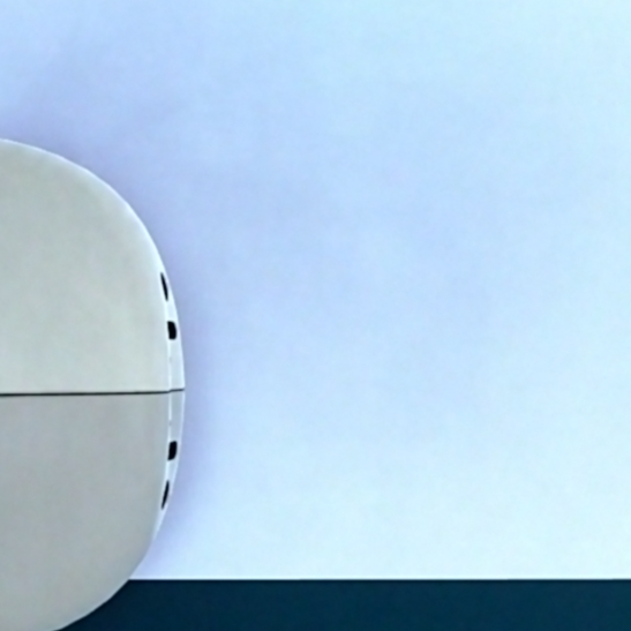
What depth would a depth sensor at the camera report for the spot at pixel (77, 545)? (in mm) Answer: 168 millimeters
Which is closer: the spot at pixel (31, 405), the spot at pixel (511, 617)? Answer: the spot at pixel (31, 405)
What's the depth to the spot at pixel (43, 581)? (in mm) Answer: 169 millimeters
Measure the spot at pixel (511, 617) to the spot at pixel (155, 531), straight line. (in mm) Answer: 78 millimeters
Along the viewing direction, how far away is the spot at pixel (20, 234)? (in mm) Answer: 169 millimeters
